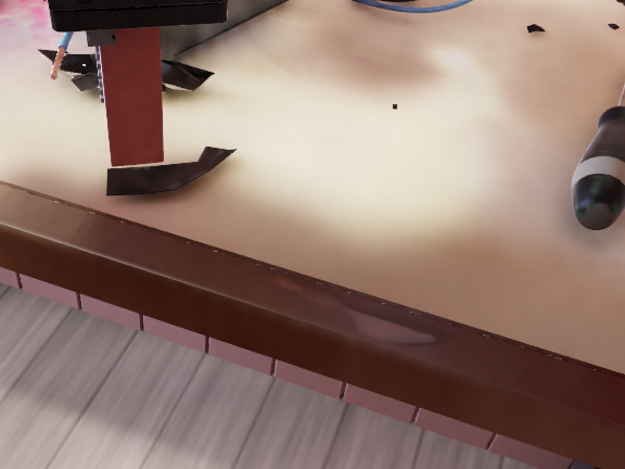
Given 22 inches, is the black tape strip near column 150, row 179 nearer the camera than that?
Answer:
yes
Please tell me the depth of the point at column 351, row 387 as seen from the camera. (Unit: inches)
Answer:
45.0 inches
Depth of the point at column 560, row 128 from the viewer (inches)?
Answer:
14.5 inches
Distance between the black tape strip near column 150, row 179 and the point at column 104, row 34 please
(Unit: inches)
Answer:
5.0 inches
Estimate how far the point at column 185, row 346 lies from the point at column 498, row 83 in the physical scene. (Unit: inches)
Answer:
36.0 inches
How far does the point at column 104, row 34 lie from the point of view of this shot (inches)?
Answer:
7.3 inches
